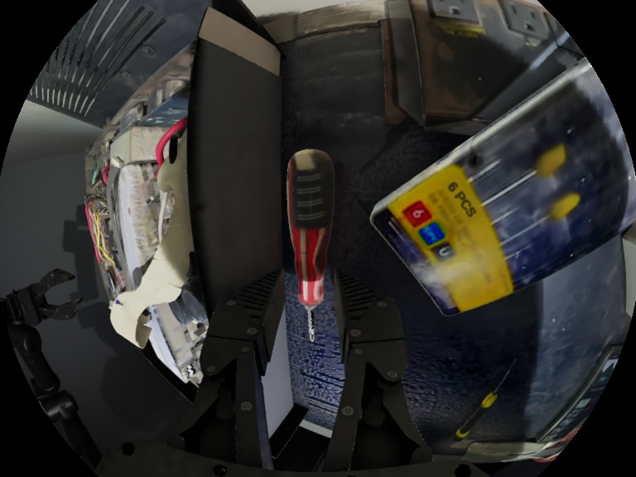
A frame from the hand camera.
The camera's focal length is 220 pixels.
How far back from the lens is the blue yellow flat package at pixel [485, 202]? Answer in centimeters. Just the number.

8.3

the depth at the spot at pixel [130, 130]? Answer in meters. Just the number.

0.128

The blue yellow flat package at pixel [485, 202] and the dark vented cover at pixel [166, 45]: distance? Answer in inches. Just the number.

10.7

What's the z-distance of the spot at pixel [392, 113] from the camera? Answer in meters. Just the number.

0.126

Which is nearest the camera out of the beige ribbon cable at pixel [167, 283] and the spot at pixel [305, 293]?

beige ribbon cable at pixel [167, 283]

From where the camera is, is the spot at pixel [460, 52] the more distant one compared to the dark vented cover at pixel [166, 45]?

No

